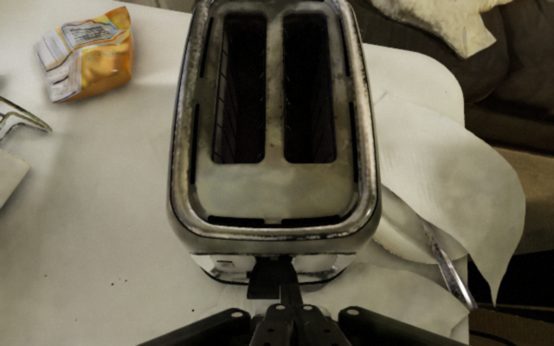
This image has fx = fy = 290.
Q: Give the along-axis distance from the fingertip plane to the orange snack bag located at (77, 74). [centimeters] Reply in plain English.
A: The gripper's remaining advance to be level with the orange snack bag located at (77, 74) is 21.7 centimeters.
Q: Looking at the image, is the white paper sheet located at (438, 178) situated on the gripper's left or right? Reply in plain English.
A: To line up with the white paper sheet located at (438, 178), the gripper must shift right.
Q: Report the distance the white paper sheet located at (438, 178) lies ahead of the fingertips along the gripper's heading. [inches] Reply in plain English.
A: Counting only the direction the gripper points, the white paper sheet located at (438, 178) is ahead of the jaw tips by 7.2 inches.
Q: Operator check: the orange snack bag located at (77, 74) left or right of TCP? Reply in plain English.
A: To grasp the orange snack bag located at (77, 74), the jaws have to slide left.
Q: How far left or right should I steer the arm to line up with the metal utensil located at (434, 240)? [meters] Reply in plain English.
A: Laterally, the metal utensil located at (434, 240) lies away from the gripper tips by 0.172 meters to the right.
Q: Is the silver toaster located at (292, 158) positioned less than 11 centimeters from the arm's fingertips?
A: Nope.
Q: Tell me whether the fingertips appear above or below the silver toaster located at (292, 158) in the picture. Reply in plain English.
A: In the picture, the fingertips are below the silver toaster located at (292, 158).
